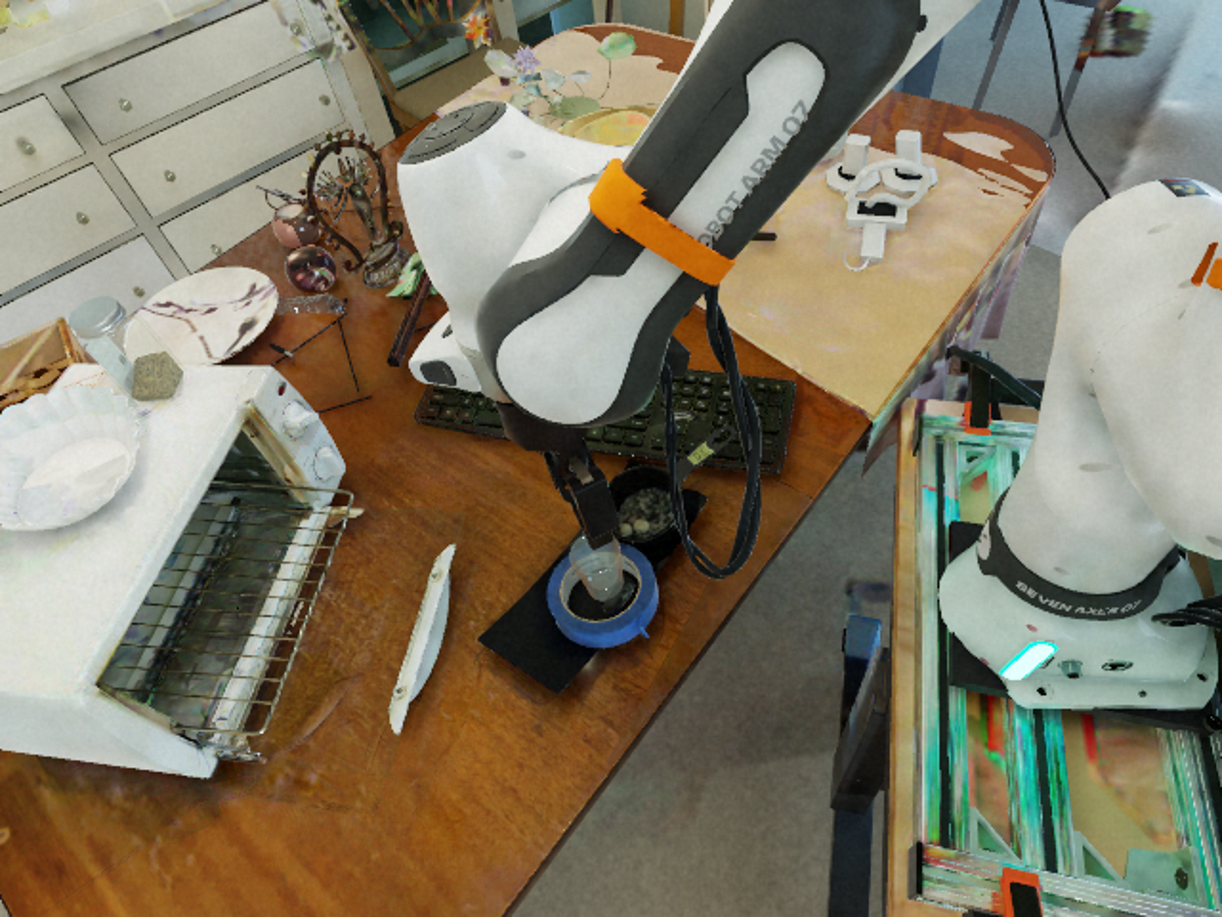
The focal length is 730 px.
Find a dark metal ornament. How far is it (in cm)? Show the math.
Position in the image: (382, 258)
Opposite edges: (326, 131), (374, 288)
Apparent size = sqrt((374 - 326)**2 + (288 - 131)**2) = 164 px
Actual size ~ 22.8 cm
Distance from the camera = focal length * actual size / apparent size = 730 * 22.8 / 164 = 101.5 cm
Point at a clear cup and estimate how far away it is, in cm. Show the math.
Position in the image: (600, 577)
Opposite edges: (574, 570), (622, 565)
Apparent size = sqrt((622 - 574)**2 + (570 - 565)**2) = 48 px
Actual size ~ 4.6 cm
Distance from the camera = focal length * actual size / apparent size = 730 * 4.6 / 48 = 70.0 cm
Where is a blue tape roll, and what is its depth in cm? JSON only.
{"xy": [608, 631], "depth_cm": 68.5}
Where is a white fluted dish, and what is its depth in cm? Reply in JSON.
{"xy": [62, 447], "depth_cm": 68.7}
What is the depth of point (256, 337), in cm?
106.8
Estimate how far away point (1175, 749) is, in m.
0.620
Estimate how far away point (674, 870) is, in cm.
127.8
